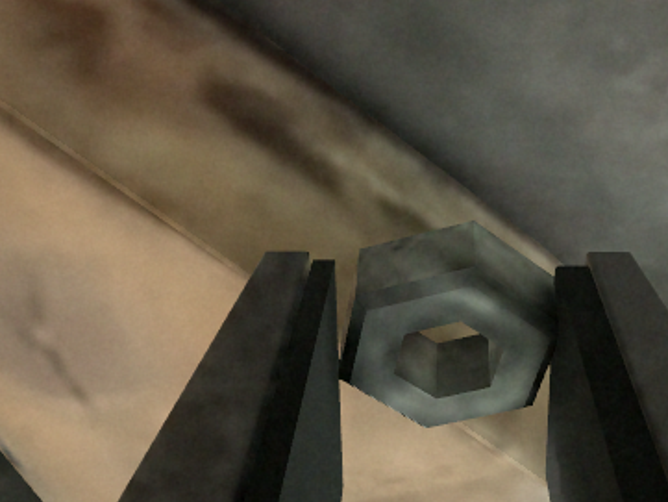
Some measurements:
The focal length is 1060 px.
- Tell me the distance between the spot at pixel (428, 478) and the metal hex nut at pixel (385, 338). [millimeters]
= 57
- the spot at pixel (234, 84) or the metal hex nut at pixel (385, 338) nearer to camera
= metal hex nut at pixel (385, 338)
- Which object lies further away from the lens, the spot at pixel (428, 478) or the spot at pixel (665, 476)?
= spot at pixel (428, 478)
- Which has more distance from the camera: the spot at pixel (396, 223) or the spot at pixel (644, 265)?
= spot at pixel (644, 265)
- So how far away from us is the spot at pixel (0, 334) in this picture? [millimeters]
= 134
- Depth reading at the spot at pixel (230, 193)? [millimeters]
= 129
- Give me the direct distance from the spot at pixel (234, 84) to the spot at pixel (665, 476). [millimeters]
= 94
